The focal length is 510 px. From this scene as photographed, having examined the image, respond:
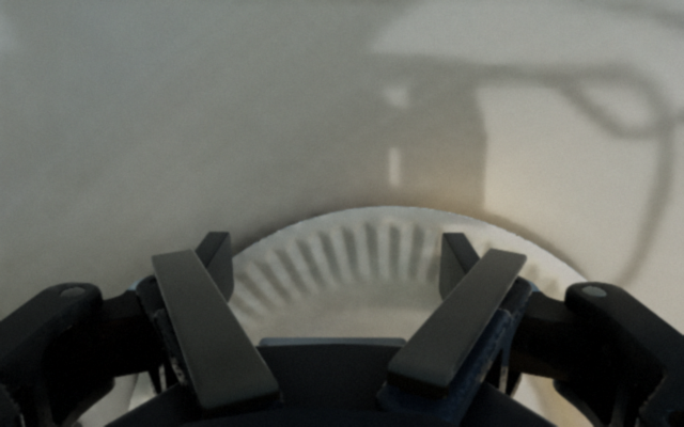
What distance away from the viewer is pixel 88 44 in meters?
0.185

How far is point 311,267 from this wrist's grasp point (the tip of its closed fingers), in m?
0.025

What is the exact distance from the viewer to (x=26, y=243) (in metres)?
0.205

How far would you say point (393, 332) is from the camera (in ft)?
0.686

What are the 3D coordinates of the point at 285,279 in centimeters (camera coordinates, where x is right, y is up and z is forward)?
(-2.2, -2.6, 19.9)

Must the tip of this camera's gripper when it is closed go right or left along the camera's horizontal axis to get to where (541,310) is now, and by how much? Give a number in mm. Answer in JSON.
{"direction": "right", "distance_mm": 49}

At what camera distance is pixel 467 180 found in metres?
0.193

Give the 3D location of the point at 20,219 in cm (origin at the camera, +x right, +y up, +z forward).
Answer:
(-12.9, -0.2, 20.3)

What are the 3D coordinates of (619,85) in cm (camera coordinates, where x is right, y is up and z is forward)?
(10.0, 4.6, 18.2)

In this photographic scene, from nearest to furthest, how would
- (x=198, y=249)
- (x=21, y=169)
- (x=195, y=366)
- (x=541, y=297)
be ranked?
(x=195, y=366) < (x=541, y=297) < (x=198, y=249) < (x=21, y=169)

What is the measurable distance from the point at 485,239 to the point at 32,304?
14.3cm

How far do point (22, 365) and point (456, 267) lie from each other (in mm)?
105

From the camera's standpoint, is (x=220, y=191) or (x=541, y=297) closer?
(x=541, y=297)

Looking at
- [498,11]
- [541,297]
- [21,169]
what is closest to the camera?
[541,297]

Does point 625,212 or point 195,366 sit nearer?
point 195,366

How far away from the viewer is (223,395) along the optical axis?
0.235 feet

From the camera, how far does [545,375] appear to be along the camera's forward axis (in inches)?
4.73

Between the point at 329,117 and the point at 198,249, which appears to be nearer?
the point at 198,249

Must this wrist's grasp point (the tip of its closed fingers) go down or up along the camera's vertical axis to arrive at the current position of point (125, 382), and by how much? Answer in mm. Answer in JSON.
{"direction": "down", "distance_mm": 60}

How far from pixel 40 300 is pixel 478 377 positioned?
9.4 cm

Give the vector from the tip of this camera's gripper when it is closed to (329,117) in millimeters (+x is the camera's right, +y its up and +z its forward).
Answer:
(-3, 50, 12)

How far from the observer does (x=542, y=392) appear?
0.213 meters

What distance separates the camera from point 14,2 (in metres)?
0.182

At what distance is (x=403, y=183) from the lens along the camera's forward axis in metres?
0.194

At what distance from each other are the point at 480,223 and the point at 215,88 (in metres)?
0.110

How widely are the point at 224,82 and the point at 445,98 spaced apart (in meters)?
0.081

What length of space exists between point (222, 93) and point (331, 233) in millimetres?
66
